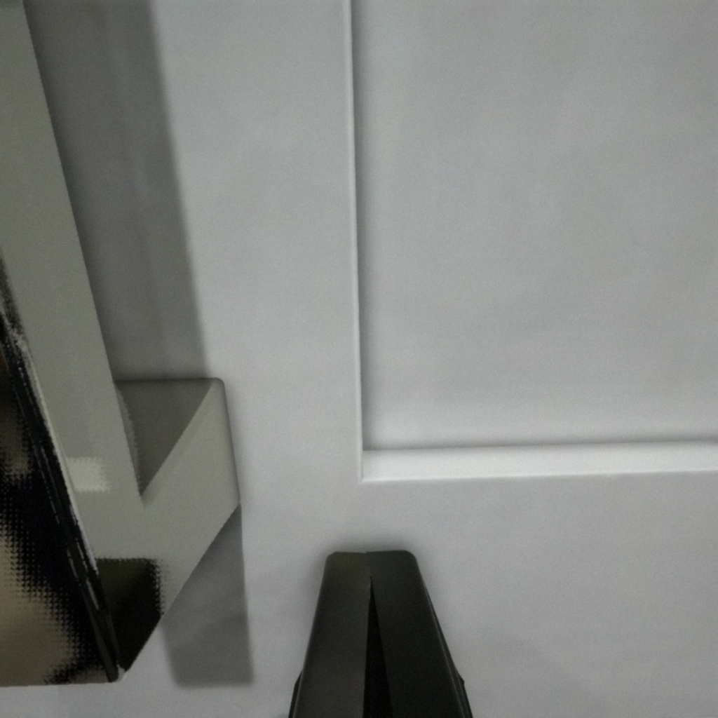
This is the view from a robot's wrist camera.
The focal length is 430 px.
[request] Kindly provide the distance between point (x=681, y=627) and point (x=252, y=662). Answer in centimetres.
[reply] 7.4
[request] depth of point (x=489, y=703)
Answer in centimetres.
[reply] 8.0
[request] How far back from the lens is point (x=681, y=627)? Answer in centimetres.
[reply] 7.4
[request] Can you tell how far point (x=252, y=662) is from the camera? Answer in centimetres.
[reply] 7.5
